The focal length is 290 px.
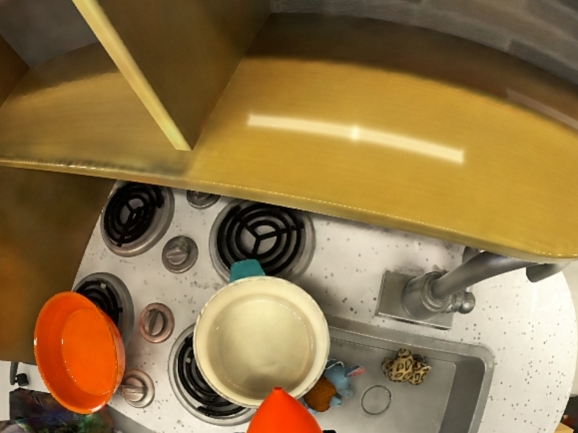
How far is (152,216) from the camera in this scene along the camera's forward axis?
0.377 meters

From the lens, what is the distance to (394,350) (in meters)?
0.342

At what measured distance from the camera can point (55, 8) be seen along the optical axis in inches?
5.96

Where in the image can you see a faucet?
(418, 304)

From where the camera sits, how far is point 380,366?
338mm

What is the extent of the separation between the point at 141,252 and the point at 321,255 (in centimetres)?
24.6

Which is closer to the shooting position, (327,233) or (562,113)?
(562,113)

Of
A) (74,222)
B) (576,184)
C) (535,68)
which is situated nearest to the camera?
(576,184)

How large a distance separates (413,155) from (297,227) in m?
0.244

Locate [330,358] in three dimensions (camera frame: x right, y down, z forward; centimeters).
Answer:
(5.7, 18.3, 34.5)

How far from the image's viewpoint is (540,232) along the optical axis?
84 millimetres

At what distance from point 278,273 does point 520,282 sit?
323 mm

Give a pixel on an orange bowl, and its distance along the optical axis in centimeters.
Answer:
(74,340), 30.2 centimeters

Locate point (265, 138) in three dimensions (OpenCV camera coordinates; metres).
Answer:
(-0.009, -0.031, 0.113)

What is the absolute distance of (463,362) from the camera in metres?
0.302

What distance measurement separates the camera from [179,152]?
0.380ft

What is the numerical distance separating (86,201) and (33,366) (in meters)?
1.188

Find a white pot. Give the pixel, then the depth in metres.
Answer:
(248, 326), 0.298 metres

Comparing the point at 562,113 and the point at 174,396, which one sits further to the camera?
the point at 174,396

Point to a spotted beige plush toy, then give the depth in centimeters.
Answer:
(414, 372), 30.5 centimeters

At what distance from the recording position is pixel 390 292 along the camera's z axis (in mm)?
299
